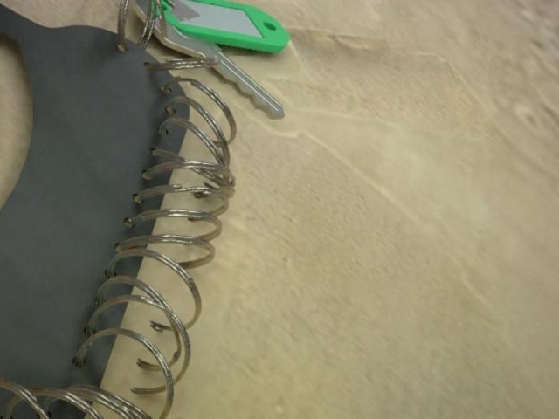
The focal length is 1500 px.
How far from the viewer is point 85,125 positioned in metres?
0.376

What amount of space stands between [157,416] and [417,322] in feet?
0.321

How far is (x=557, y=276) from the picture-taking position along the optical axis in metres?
0.455

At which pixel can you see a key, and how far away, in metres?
(204, 18), 0.443 metres

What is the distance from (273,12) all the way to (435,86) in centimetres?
6.1

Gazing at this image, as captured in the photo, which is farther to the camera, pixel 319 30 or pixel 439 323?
pixel 319 30

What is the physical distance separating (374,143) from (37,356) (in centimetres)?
16.7

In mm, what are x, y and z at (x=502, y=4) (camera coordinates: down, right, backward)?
(-77, 84, -569)

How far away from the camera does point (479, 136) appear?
489 mm

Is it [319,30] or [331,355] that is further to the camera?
[319,30]

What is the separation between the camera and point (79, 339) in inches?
12.77

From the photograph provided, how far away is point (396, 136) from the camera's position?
0.462 m

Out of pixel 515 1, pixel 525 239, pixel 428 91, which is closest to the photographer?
pixel 525 239

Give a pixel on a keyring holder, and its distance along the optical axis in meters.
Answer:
[15, 325], 0.318 meters

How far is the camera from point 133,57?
406 millimetres

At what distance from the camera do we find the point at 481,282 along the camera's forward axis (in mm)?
431

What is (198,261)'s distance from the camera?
36.3cm

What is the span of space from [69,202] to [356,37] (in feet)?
0.549

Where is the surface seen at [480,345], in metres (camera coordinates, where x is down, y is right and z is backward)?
(0.037, 0.055, -0.409)
